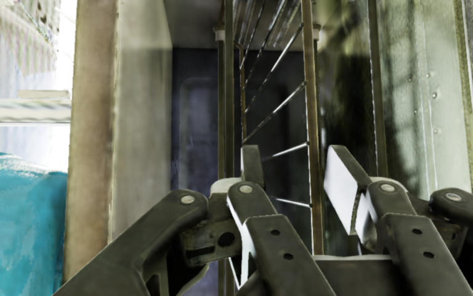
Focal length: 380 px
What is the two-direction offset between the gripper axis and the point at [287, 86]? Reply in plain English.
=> To center the point at [287, 86] on the tool axis, the gripper moves 2.0 inches to the right and 1.4 inches down.
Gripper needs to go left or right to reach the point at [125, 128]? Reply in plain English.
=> In this image, the point at [125, 128] sits on the gripper's left.
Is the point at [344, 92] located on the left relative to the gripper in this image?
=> No.
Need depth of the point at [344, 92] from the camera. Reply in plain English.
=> In this image, the depth of the point at [344, 92] is roughly 13.8 inches.
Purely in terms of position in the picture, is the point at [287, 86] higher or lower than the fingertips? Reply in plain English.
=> In the picture, the point at [287, 86] appears higher than the fingertips.
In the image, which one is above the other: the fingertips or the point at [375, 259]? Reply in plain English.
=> In the image, the fingertips are above the point at [375, 259].
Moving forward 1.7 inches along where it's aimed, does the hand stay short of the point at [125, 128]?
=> No.
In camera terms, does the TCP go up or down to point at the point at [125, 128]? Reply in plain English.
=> To point straight at the point at [125, 128], the robot's hand shifts in its camera picture up.
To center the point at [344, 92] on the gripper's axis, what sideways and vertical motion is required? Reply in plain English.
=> The alignment correction needed for the point at [344, 92] in the gripper's frame is 3.3 inches to the right and 0.6 inches down.
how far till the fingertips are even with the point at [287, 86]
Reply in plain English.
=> The remaining forward travel before the fingers are even with the point at [287, 86] is 11.7 inches.
